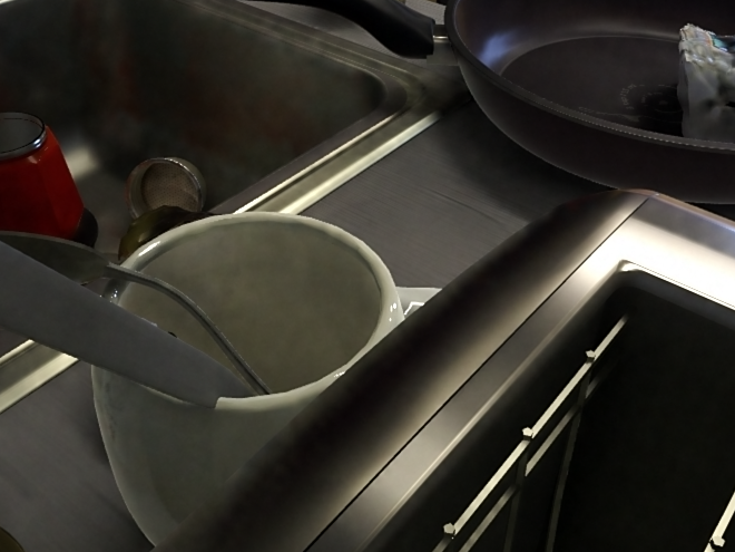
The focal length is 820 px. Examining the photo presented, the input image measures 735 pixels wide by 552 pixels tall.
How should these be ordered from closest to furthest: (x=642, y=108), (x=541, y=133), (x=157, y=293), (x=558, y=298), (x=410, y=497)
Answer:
(x=410, y=497)
(x=558, y=298)
(x=157, y=293)
(x=541, y=133)
(x=642, y=108)

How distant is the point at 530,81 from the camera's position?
599 mm

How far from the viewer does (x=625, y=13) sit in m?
0.674

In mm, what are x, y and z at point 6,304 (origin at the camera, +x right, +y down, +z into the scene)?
(-59, 5, 134)

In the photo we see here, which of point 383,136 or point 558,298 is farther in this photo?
point 383,136

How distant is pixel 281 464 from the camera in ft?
0.385

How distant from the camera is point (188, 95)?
76.7cm

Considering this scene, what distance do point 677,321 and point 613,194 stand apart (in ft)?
0.112

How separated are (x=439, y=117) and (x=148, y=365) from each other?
0.415 m

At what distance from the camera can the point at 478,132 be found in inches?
21.66

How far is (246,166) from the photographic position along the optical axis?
76.5 centimetres

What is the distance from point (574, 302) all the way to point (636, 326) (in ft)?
0.080

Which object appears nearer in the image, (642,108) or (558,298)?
(558,298)

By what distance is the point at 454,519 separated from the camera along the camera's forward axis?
137 millimetres

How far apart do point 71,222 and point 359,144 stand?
1.012 feet

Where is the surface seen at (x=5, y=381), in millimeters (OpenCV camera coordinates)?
(-160, 47, 363)

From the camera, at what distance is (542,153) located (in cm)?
49.6
